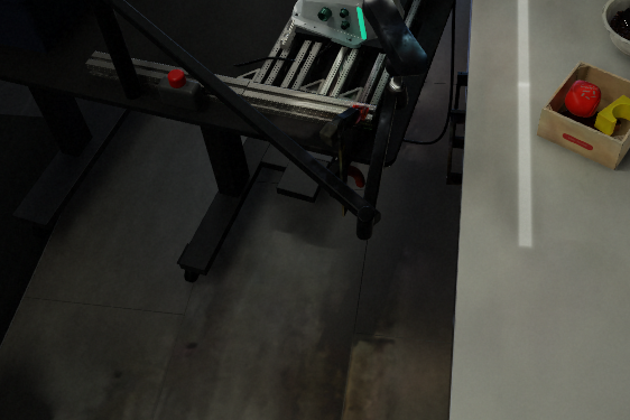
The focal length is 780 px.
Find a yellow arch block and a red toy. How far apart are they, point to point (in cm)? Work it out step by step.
Yellow arch block: pixel (621, 106), depth ≈ 124.1 cm
Red toy: pixel (577, 95), depth ≈ 123.4 cm
Offset across the image ≈ 7.4 cm
Depth offset = 124.1 - 123.4 = 0.7 cm
Total distance = √(offset across the image² + depth offset²) = √(7.4² + 0.7²) = 7.4 cm
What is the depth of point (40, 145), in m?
2.52
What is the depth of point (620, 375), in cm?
100.2
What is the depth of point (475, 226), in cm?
116.6
